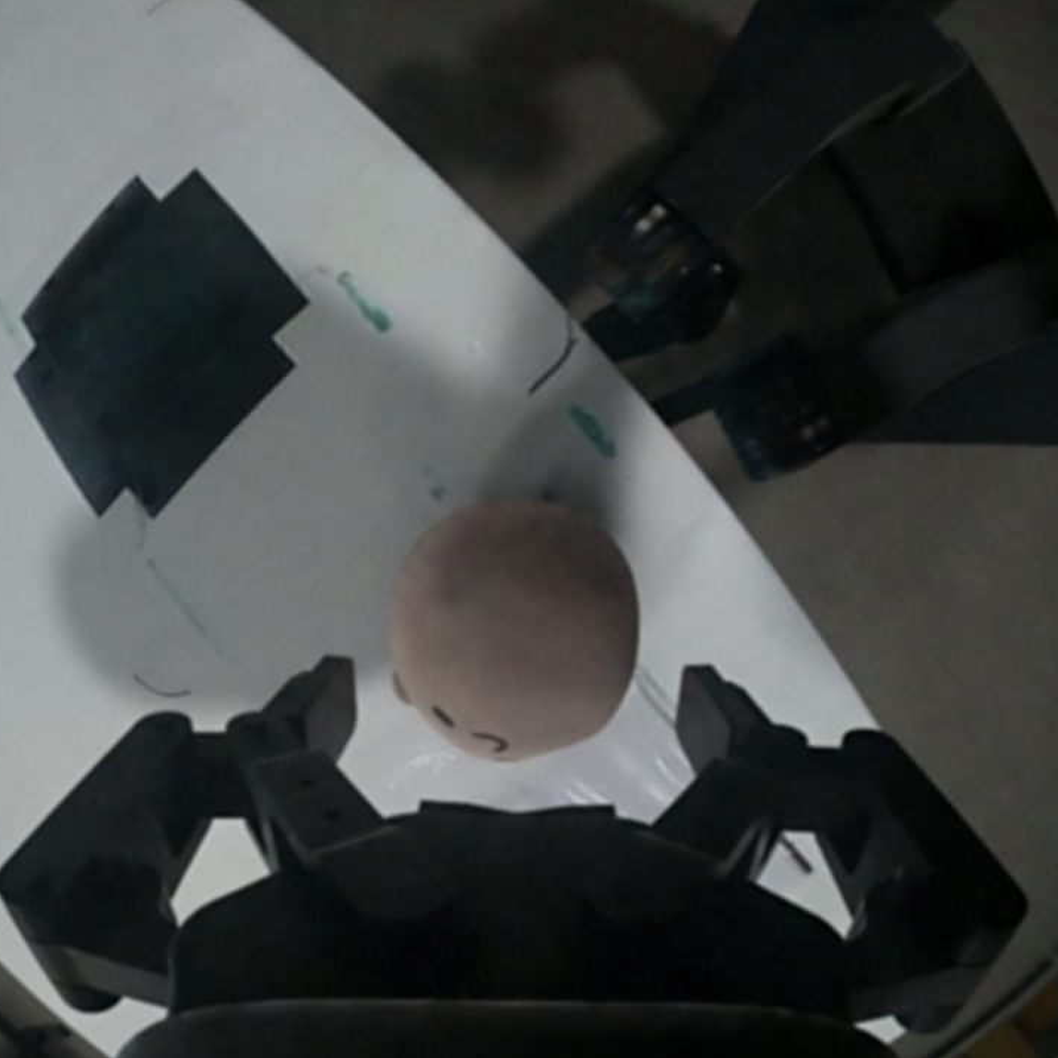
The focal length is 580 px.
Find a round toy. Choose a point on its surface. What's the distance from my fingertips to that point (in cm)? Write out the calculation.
Where the fingertips would meet: pixel (517, 688), depth: about 14.7 cm
Round toy: pixel (554, 615), depth: about 16.1 cm
Ahead = object depth - fingertip depth = 16.1 - 14.7 = 1.4 cm
Right of the fingertips: about 1.1 cm
Down from the fingertips: about -1.7 cm
Distance = sqrt(ahead^2 + right^2 + down^2) = sqrt(1.4^2 + 1.1^2 + (-1.7)^2) = 2.5 cm
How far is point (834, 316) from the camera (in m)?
0.950
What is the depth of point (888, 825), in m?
0.066
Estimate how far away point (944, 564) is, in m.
0.978
